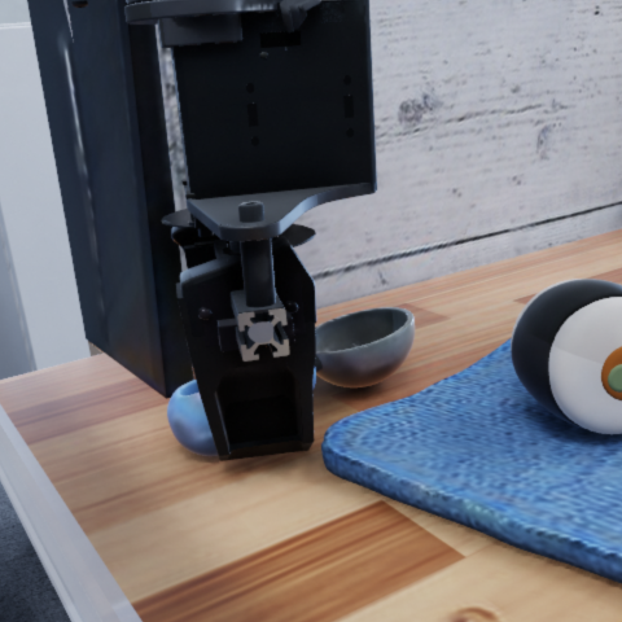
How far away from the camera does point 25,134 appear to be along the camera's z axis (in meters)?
0.799

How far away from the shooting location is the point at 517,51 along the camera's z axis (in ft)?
1.198

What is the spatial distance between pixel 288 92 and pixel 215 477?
9.7cm

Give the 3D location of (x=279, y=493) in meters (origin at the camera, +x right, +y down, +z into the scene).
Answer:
(-0.008, 0.044, 0.195)

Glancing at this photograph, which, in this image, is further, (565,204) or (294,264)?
(565,204)

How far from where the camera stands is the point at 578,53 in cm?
38.4

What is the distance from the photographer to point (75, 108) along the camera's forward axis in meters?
0.280

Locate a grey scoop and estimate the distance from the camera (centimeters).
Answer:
(382,347), 23.5 centimeters

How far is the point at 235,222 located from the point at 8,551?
120.8cm

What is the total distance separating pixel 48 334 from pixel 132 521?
0.701 meters

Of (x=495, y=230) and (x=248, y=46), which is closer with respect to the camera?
(x=248, y=46)

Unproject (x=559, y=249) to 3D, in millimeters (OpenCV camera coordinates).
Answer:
(121, -30, 397)

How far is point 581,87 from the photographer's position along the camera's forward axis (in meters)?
0.390

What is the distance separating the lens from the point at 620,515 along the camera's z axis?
16.1 cm

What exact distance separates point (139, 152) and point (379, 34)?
132 millimetres

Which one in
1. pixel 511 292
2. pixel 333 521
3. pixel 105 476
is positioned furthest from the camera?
pixel 511 292

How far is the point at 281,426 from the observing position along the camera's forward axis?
0.206 metres

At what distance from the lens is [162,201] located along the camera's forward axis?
0.806ft
